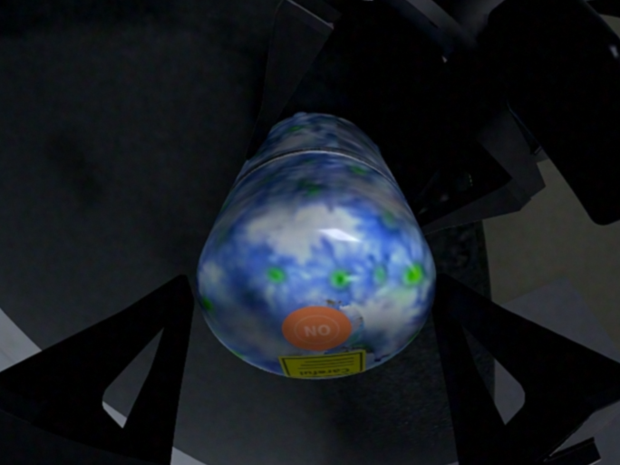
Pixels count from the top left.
Query: I'd like the distance from the camera to the spot at (x=484, y=114). (Unit: centimetres) Just the number.
Result: 10.7
Query: Is the spot at (x=485, y=428) less than 20 cm out from the lens? Answer yes or no.
Result: Yes.
Query: Camera-to-spot at (x=168, y=333) range in centimetres? Just the number.
Result: 10.3
Query: how far between the spot at (x=586, y=454) and the spot at (x=450, y=176)
(Unit: centimetres) Just the number.
Result: 15.4
